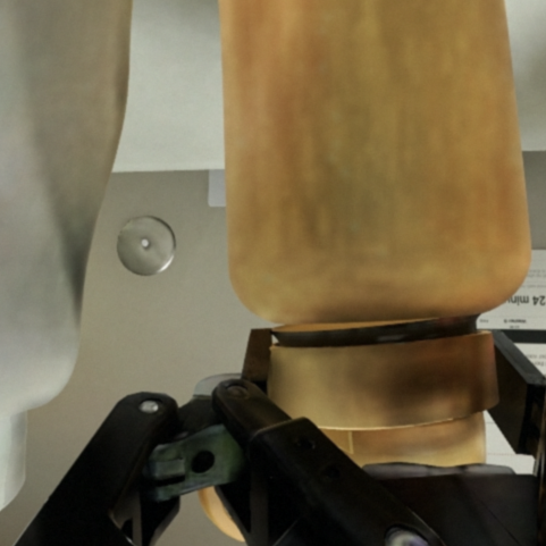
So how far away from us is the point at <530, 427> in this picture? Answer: Around 12.8 centimeters.
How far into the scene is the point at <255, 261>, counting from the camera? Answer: Around 12.9 centimeters.
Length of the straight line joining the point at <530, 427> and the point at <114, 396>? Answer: Around 86.1 centimeters.
